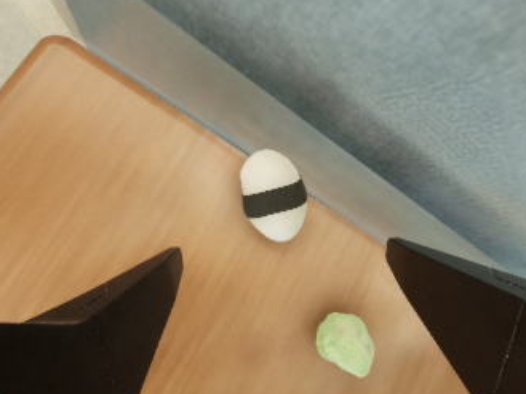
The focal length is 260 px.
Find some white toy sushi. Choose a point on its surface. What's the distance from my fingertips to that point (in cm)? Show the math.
Where the fingertips would meet: at (284, 257), depth ≈ 11.1 cm
White toy sushi: at (267, 191), depth ≈ 13.5 cm
Forward = object depth − fingertip depth = 13.5 − 11.1 = 2.4 cm
Right of the fingertips ≈ -0.5 cm
Down from the fingertips ≈ -2.7 cm
Total distance = √(forward² + right² + down²) = √(2.4² + (-0.5)² + (-2.7)²) = 3.6 cm
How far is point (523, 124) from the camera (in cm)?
14.2
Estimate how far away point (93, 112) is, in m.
0.15
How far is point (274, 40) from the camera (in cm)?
16.0
